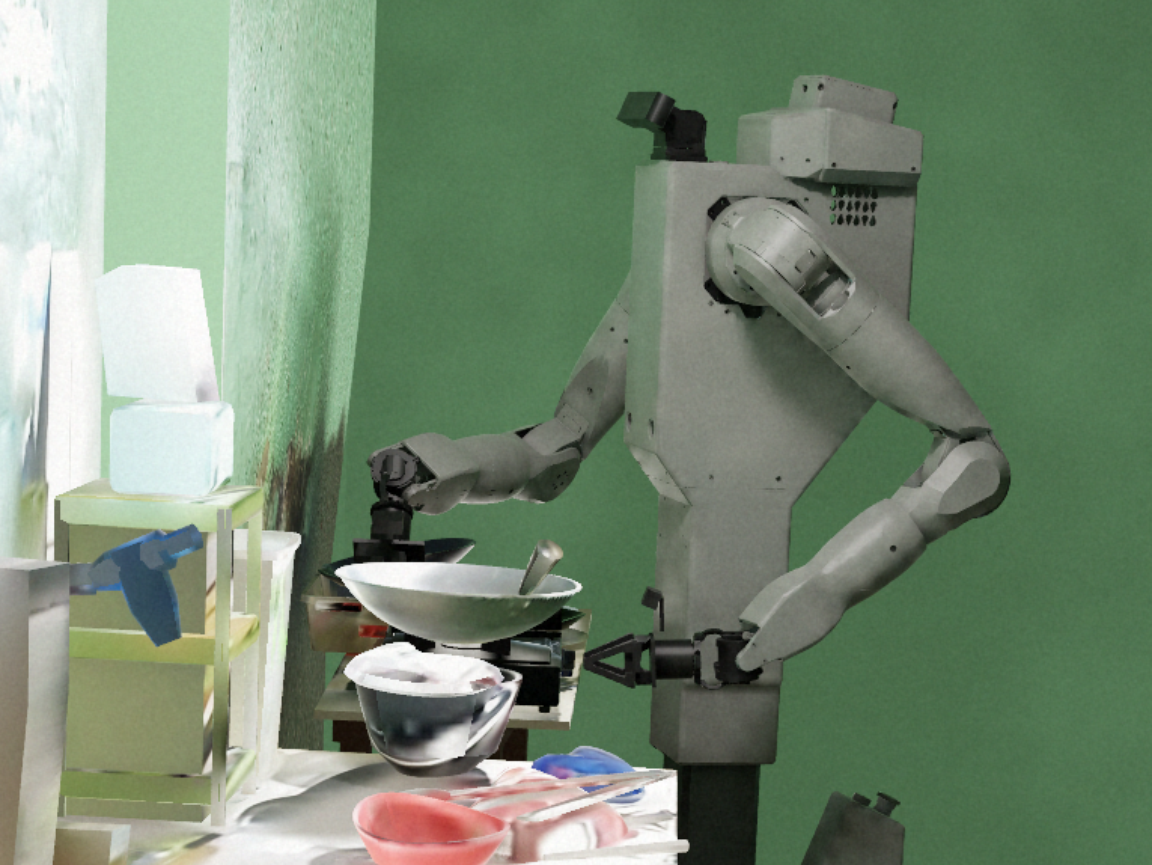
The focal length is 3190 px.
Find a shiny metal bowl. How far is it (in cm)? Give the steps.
Position in the image: (440, 725)
Edge pixels: (369, 733), (508, 718)
Span in the image = sqrt((508 - 369)^2 + (733 - 718)^2) = 140 px
Actual span ≈ 16.8 cm
Depth = focal length * actual span / span in the image = 3190 * 16.8 / 140 = 382.8 cm
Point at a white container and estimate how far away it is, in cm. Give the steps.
Position in the image: (163, 363)
Edge pixels: (157, 265), (175, 495)
Span in the image = sqrt((175 - 157)^2 + (495 - 265)^2) = 231 px
Actual span ≈ 24.7 cm
Depth = focal length * actual span / span in the image = 3190 * 24.7 / 231 = 341.1 cm
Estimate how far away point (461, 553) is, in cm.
491.8
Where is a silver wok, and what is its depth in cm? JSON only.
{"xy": [491, 614], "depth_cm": 424.0}
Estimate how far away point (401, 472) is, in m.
4.62
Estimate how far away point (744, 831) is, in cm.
483.4
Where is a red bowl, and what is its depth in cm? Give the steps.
Position in the image: (416, 825)
Edge pixels: (357, 827), (502, 840)
Span in the image = sqrt((502 - 357)^2 + (840 - 827)^2) = 146 px
Actual span ≈ 14.9 cm
Depth = focal length * actual span / span in the image = 3190 * 14.9 / 146 = 325.6 cm
